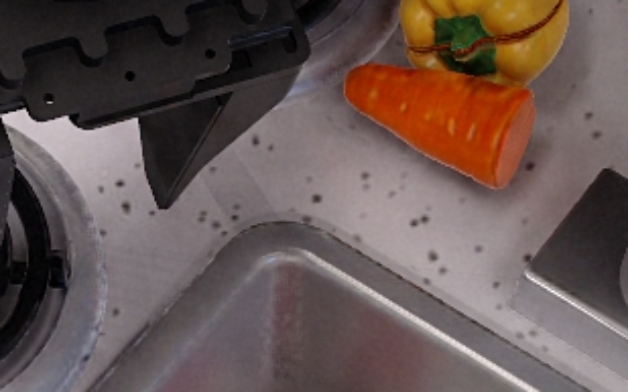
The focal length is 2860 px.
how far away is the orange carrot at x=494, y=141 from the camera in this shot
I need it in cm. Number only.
85.8
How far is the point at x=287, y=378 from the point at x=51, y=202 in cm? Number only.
9.9
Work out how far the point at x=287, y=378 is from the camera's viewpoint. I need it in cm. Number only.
89.5
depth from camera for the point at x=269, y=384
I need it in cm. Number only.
89.5
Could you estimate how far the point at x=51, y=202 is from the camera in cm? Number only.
85.3
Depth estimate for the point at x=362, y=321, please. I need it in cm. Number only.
85.9
